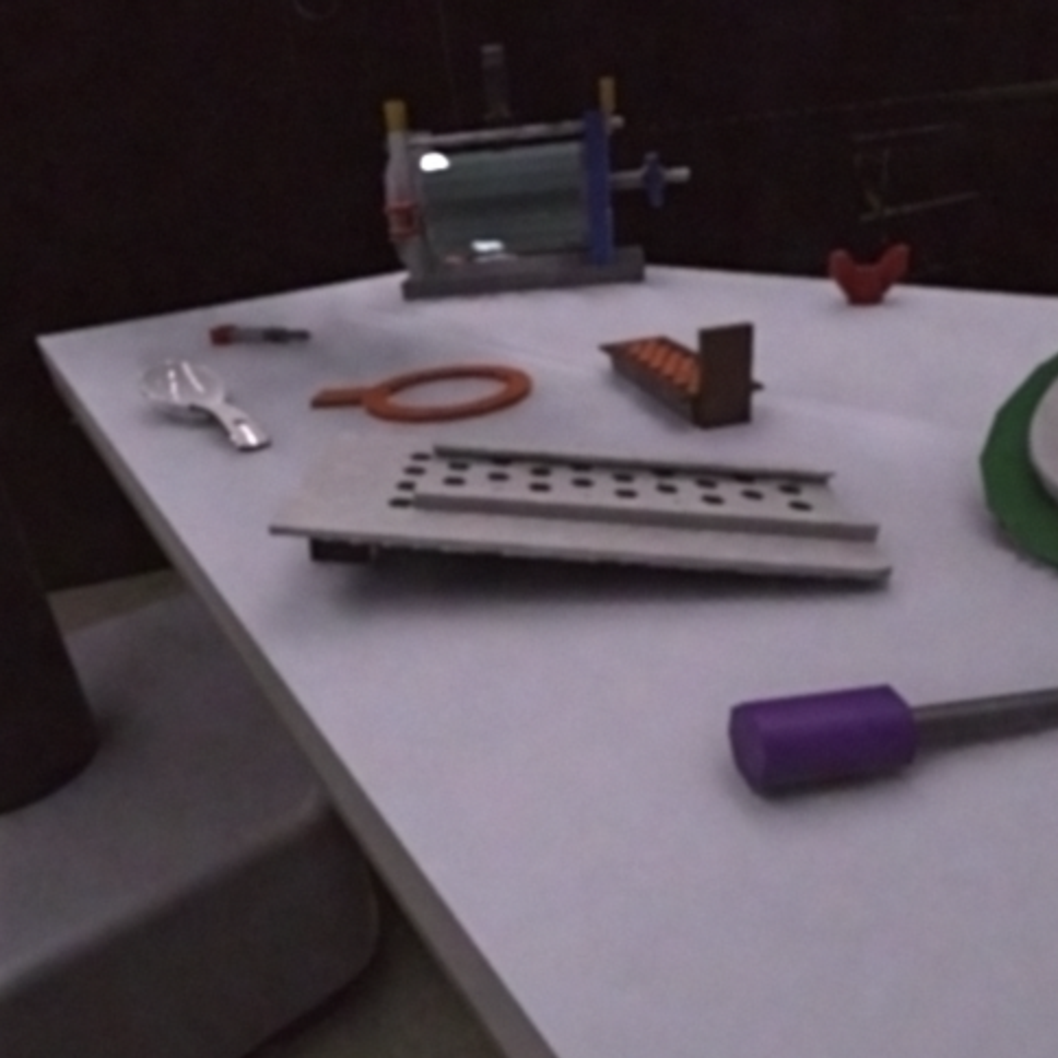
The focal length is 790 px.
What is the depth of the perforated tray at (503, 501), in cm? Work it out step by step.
Physical size ≈ 16.3 cm
Endpoints: (291, 495), (849, 512)
Size in the image = √((849 − 291)² + (512 − 495)²) = 558 px
Depth = focal length × physical size / size in the image = 790 × 16.3 / 558 = 23.1 cm
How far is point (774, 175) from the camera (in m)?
1.546
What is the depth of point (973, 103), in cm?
108.4
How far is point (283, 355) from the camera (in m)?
0.548
